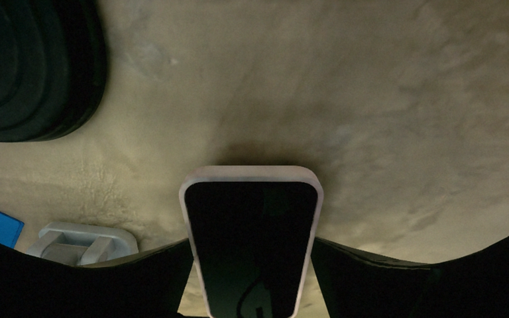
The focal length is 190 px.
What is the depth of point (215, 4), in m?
0.082
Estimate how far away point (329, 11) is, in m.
0.082
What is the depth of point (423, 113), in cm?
10.0
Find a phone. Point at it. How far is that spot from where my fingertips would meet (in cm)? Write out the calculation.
Where the fingertips would meet: at (251, 230), depth ≈ 12.4 cm
Phone: at (235, 248), depth ≈ 11.8 cm
Ahead = object depth - fingertip depth = 11.8 - 12.4 = -0.6 cm
Right of the fingertips ≈ -1.0 cm
Down from the fingertips ≈ 0.9 cm
Total distance = √(ahead² + right² + down²) = √((-0.6)² + (-1.0)² + 0.9²) = 1.5 cm
